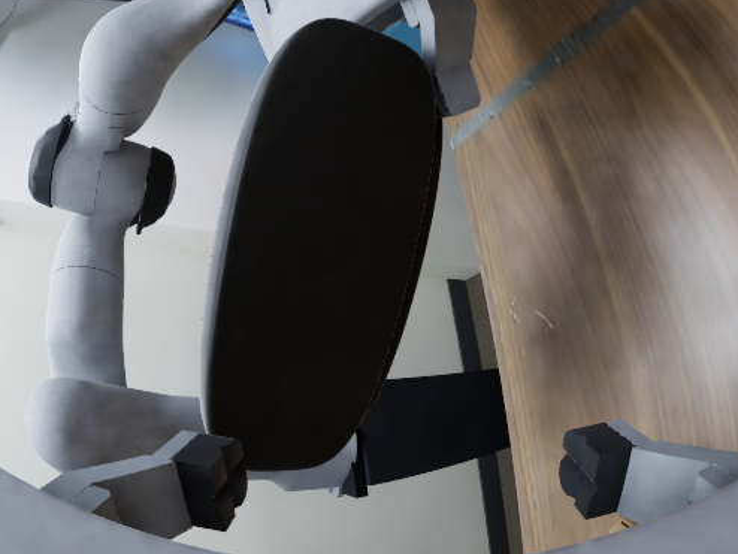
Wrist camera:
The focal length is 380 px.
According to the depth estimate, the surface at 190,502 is 6.7 centimeters from the camera.
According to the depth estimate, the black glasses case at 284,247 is 10.2 centimeters from the camera.
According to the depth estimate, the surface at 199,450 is 7.2 centimeters from the camera.
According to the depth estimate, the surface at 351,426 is 13.6 centimeters from the camera.
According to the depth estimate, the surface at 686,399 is 15.6 centimeters from the camera.
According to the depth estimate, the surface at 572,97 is 23.5 centimeters from the camera.
